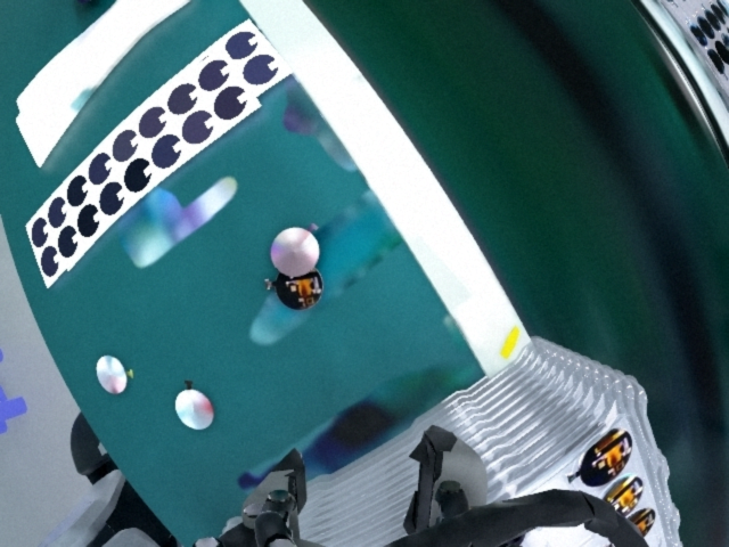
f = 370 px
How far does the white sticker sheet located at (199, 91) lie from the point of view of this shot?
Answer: 32.9 cm.
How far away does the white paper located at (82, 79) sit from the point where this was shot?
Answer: 32.2 cm.
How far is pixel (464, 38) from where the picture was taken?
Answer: 33.5 cm.
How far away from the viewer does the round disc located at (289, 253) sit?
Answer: 33.3 cm.
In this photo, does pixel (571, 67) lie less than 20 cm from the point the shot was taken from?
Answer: No.
